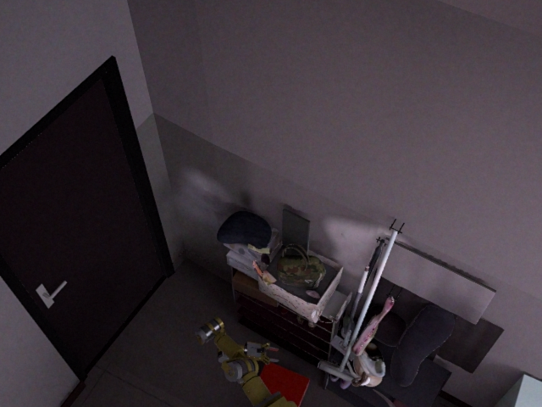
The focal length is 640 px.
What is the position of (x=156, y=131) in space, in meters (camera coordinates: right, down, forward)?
(-0.646, -0.408, 3.613)

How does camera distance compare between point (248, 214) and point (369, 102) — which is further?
point (248, 214)

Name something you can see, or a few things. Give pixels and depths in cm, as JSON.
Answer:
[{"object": "dark elongated cushion", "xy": [419, 346], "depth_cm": 341.7}, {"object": "dark blue cloth", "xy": [250, 231], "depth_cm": 356.3}, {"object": "camouflage bag", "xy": [294, 275], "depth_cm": 341.4}]

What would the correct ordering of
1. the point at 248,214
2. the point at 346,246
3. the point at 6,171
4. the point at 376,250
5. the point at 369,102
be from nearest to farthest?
the point at 369,102 → the point at 6,171 → the point at 376,250 → the point at 346,246 → the point at 248,214

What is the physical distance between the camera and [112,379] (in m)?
4.263

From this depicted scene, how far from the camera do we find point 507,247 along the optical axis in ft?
8.885

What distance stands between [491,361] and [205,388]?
182.4 cm

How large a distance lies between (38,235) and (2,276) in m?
0.273

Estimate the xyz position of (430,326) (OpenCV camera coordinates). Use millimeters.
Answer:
(836, 645, 3359)

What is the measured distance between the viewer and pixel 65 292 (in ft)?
11.965

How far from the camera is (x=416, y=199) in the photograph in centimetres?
280.3

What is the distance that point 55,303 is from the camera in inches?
142.01

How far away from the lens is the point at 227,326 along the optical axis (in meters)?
4.470

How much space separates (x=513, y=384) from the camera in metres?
3.550

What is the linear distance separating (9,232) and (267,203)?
1.319 meters

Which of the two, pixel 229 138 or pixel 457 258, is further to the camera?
pixel 229 138

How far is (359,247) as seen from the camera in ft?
10.993

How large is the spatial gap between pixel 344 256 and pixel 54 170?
156.6cm
